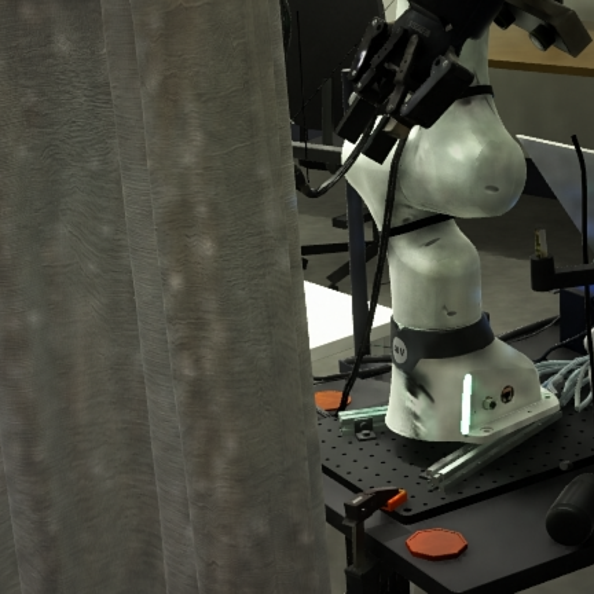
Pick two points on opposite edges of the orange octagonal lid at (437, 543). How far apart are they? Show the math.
Actual span: about 6.6 cm
Endpoints: (408, 548), (466, 540)
Span in pixels = sqrt((466 - 408)^2 + (548 - 540)^2) = 59 px
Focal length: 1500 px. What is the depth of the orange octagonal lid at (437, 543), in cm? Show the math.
Depth = focal length * actual span / span in pixels = 1500 * 6.6 / 59 = 167.8 cm
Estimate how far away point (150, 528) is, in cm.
156.4
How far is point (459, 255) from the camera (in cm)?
181.0
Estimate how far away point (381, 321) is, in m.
2.648
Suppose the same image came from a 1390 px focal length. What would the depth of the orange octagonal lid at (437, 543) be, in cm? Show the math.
Depth = focal length * actual span / span in pixels = 1390 * 6.6 / 59 = 155.5 cm
